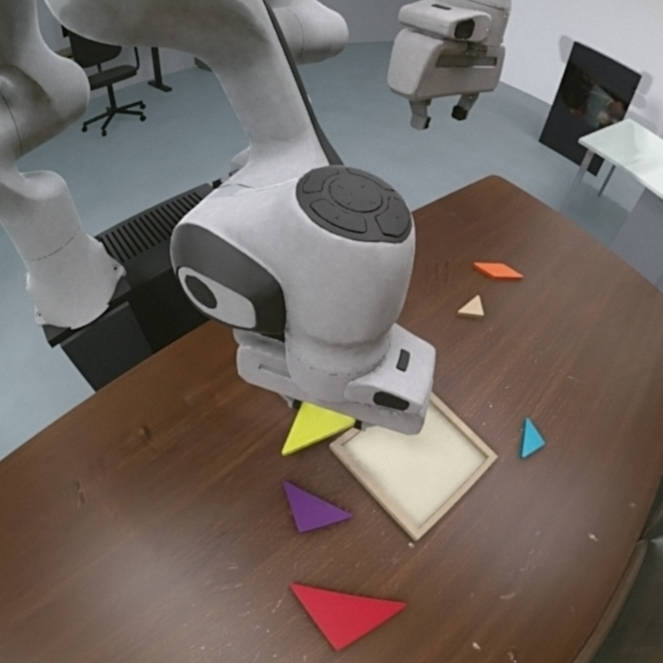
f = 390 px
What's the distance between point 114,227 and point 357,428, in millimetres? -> 805mm
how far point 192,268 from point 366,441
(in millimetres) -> 325mm
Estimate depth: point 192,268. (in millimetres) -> 246mm
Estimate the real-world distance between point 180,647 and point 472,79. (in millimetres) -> 733mm
